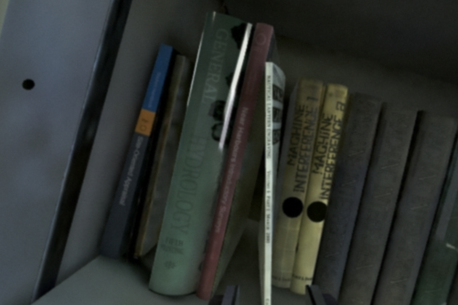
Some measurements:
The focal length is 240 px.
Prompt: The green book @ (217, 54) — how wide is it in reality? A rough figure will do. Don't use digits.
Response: five centimetres

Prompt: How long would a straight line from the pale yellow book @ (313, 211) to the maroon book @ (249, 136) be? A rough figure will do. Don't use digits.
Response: twelve centimetres

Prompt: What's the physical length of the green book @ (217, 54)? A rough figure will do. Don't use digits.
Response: twenty-seven centimetres

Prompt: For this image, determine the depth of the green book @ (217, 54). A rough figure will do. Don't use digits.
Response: twenty-one centimetres

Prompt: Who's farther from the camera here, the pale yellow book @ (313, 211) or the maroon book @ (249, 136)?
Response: the pale yellow book

